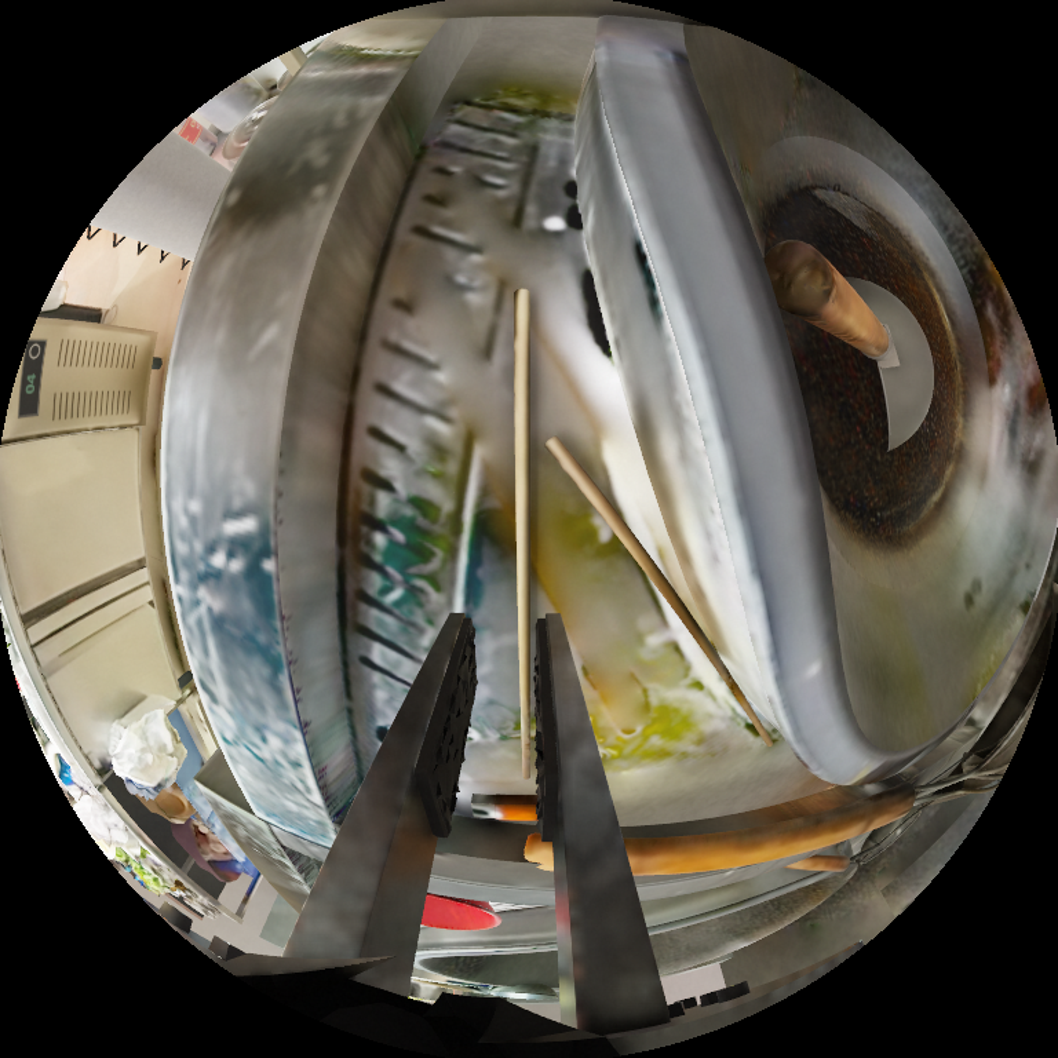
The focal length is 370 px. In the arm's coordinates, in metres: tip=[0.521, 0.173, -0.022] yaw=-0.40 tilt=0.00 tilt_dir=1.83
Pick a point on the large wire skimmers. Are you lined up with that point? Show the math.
Large wire skimmers: pixel (740, 845)
Spot straight below the gripper: (515, 565)
Offset right in the picture ≈ 0.143 m
Offset up in the picture ≈ -0.175 m
Picture right, in the arm's axes = (cos(yaw), sin(yaw)) = (cos(-0.40), sin(-0.40)) = (0.921, -0.389)
Picture up, in the arm's axes = (-sin(yaw), cos(yaw)) = (0.389, 0.921)
Move = offset right × picture right + offset up × picture up = 0.143 × (0.921, -0.389) + (-0.175) × (0.389, 0.921) = (0.064, -0.217) m
New position = tip + move = (0.521, 0.173) + (0.064, -0.217) = (0.585, -0.044) m
Distance to move = √(0.064² + (-0.217)²) = 0.226 m
Lined up (within 0.02 m)? 0.226 ≥ 0.02, so no
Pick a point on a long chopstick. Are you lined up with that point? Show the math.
Long chopstick: pixel (675, 604)
Spot straight below the gripper: (515, 565)
Offset right in the picture ≈ 0.076 m
Offset up in the picture ≈ -0.018 m
Picture right, in the arm's axes = (cos(yaw), sin(yaw)) = (cos(-0.40), sin(-0.40)) = (0.921, -0.389)
Picture up, in the arm's axes = (-sin(yaw), cos(yaw)) = (0.389, 0.921)
Move = offset right × picture right + offset up × picture up = 0.076 × (0.921, -0.389) + (-0.018) × (0.389, 0.921) = (0.063, -0.046) m
New position = tip + move = (0.521, 0.173) + (0.063, -0.046) = (0.584, 0.127) m
Distance to move = √(0.063² + (-0.046)²) = 0.078 m
Lined up (within 0.02 m)? 0.078 ≥ 0.02, so no
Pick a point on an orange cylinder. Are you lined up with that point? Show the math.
Orange cylinder: pixel (526, 809)
Spot straight below the gripper: (515, 565)
Offset right in the picture ≈ 0.006 m
Offset up in the picture ≈ -0.176 m
Picture right, in the arm's axes = (cos(yaw), sin(yaw)) = (cos(-0.40), sin(-0.40)) = (0.921, -0.389)
Picture up, in the arm's axes = (-sin(yaw), cos(yaw)) = (0.389, 0.921)
Move = offset right × picture right + offset up × picture up = 0.006 × (0.921, -0.389) + (-0.176) × (0.389, 0.921) = (-0.063, -0.164) m
New position = tip + move = (0.521, 0.173) + (-0.063, -0.164) = (0.458, 0.009) m
Distance to move = √((-0.063)² + (-0.164)²) = 0.176 m
Lined up (within 0.02 m)? 0.176 ≥ 0.02, so no
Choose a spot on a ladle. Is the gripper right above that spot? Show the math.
Ladle: pixel (836, 312)
Spot straight below the gripper: (515, 565)
Offset right in the picture ≈ 0.131 m
Offset up in the picture ≈ 0.118 m
Picture right, in the arm's axes = (cos(yaw), sin(yaw)) = (cos(-0.40), sin(-0.40)) = (0.921, -0.389)
Picture up, in the arm's axes = (-sin(yaw), cos(yaw)) = (0.389, 0.921)
Move = offset right × picture right + offset up × picture up = 0.131 × (0.921, -0.389) + 0.118 × (0.389, 0.921) = (0.167, 0.058) m
New position = tip + move = (0.521, 0.173) + (0.167, 0.058) = (0.688, 0.231) m
Distance to move = √(0.167² + 0.058²) = 0.177 m
Lined up (within 0.02 m)? 0.177 ≥ 0.02, so no
